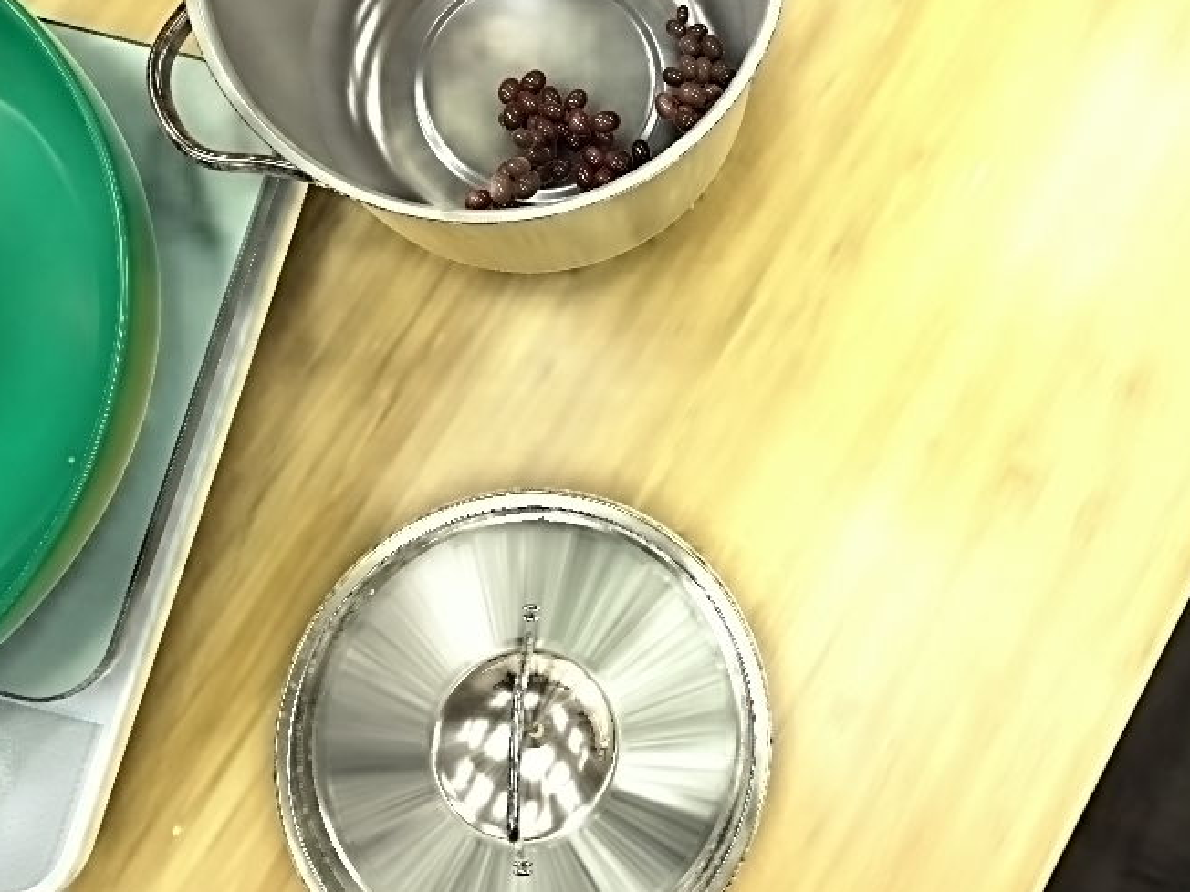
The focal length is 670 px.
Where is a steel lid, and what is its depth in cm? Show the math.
Location: (634, 814)
Opposite edges: (273, 748), (772, 748)
Apparent span = 772 - 273 = 499 px
Real span ≈ 12.0 cm
Distance from the camera = focal length × real span / apparent span = 670 × 12.0 / 499 = 16.1 cm
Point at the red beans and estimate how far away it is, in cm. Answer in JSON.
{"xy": [676, 30], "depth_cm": 17.9}
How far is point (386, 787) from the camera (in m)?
0.162
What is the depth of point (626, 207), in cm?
14.3
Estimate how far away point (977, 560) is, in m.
0.177
